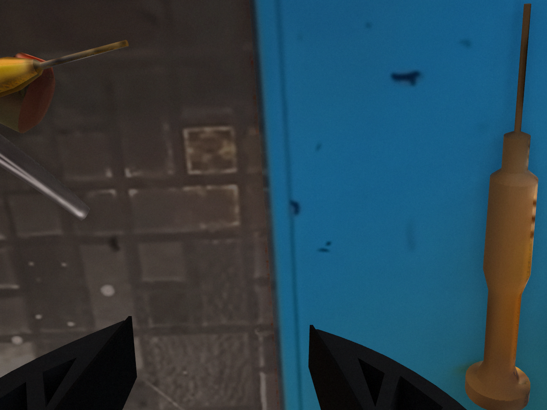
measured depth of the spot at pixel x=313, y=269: 20.6 centimetres
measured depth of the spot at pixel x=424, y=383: 11.0 centimetres
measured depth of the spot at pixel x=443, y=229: 20.0 centimetres
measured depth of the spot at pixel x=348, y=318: 21.5 centimetres
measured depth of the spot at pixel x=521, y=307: 21.3 centimetres
